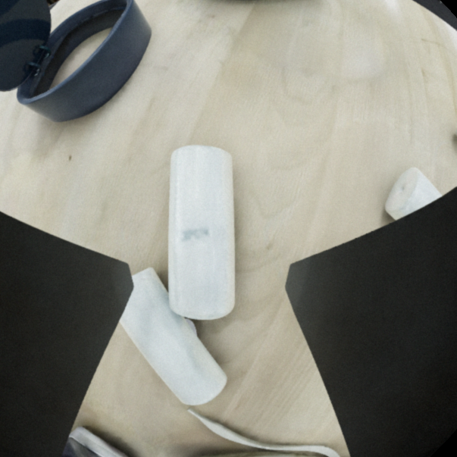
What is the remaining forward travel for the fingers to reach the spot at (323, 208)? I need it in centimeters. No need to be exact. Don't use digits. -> Five centimetres.
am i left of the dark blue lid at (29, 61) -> No.
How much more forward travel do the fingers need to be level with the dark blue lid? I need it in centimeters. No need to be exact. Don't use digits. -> Eleven centimetres.
